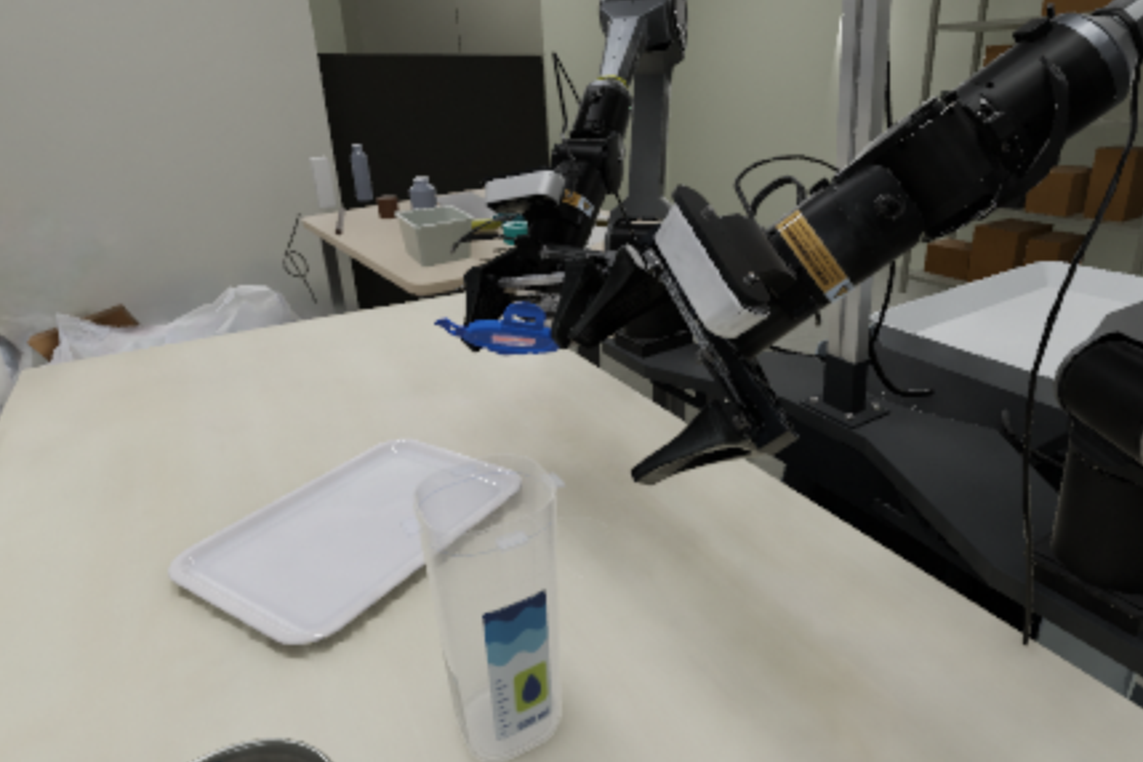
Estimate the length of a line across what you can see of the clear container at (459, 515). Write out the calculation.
True span ≈ 17.7 cm
Edges: (479, 759), (482, 455)
Apparent span = √((482 − 479)² + (759 − 455)²) = 304 px
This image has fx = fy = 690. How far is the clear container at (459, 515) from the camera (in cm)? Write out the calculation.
Distance = focal length × true span / apparent span = 690 × 17.7 / 304 = 40.2 cm
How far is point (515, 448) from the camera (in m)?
0.765
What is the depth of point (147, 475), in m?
0.724
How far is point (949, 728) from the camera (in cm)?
42.9
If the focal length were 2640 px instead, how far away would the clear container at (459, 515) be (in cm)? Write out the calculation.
Distance = focal length × true span / apparent span = 2640 × 17.7 / 304 = 153.7 cm
